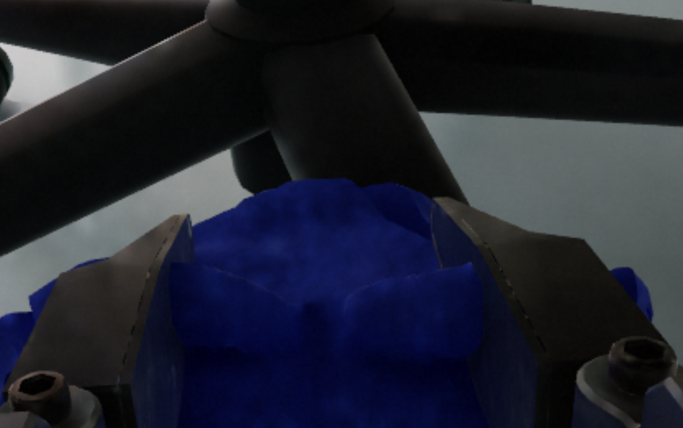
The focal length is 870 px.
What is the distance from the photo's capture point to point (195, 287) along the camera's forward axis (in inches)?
4.33

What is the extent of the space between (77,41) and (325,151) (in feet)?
0.656

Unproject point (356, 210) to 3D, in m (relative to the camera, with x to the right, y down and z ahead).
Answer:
(0.003, -0.001, 0.163)

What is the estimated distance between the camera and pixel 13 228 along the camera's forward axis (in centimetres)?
29.7

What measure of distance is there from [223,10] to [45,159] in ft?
0.310

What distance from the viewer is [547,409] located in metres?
0.085

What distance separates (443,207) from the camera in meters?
0.129

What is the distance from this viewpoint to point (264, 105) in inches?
12.98

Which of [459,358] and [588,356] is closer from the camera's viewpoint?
[588,356]

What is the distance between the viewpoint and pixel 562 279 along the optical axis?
97 mm

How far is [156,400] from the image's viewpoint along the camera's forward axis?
0.093m

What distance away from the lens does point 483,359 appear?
106 mm

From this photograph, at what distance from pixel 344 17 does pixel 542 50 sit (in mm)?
76

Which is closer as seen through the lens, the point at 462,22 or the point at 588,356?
the point at 588,356

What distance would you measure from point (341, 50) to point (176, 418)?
0.230 metres

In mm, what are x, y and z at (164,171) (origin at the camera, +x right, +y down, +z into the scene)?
(-67, -16, 323)

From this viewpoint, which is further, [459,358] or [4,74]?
[4,74]
